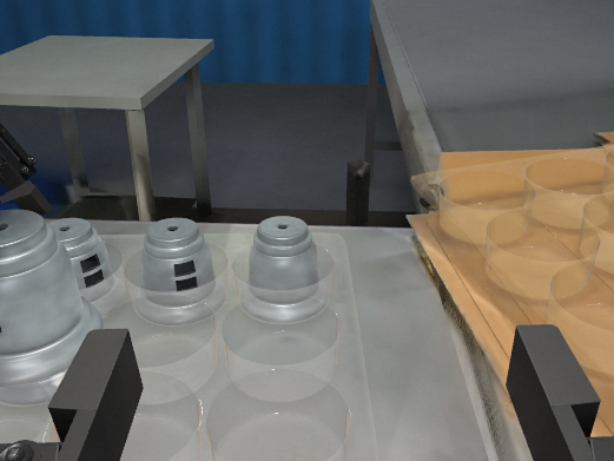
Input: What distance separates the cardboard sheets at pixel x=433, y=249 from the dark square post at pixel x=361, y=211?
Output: 0.724 meters
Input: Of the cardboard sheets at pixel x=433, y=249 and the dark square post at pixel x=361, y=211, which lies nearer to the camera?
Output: the cardboard sheets
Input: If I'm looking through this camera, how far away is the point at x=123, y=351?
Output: 0.108 meters
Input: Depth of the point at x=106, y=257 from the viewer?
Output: 0.613 meters
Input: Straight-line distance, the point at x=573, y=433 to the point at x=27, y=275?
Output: 0.328 meters
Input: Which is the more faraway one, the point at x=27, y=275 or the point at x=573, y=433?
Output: the point at x=27, y=275
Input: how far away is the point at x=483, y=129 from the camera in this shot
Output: 1.035 meters
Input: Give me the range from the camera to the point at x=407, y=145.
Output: 1.094 meters
